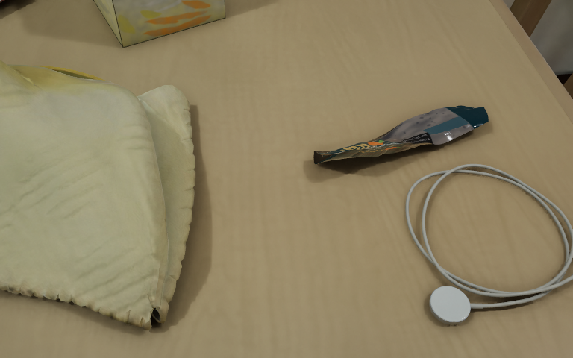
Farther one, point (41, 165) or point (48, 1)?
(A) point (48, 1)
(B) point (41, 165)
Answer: (A)
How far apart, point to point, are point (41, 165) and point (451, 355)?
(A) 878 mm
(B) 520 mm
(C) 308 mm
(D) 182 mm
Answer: (C)
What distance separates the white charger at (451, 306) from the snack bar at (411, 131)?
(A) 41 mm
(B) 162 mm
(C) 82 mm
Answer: (B)
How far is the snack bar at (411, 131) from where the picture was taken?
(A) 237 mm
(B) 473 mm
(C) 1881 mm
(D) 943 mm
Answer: (B)
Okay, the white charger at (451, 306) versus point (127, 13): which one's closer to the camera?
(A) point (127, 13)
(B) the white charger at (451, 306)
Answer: (B)
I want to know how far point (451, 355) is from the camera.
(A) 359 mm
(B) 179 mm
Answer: (A)
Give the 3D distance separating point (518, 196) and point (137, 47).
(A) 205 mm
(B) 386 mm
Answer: (B)
